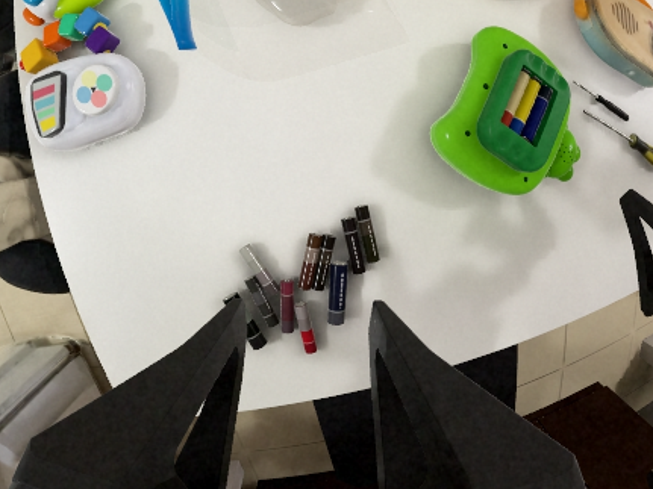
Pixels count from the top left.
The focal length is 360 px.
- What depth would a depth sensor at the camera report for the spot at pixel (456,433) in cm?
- 4.9 cm
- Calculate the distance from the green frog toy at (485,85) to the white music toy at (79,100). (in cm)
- 29.4 cm
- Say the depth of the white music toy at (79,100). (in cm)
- 21.2 cm
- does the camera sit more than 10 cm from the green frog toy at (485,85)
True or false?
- true
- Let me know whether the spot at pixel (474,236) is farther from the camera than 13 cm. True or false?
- true
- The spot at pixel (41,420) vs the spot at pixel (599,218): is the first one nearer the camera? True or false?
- false
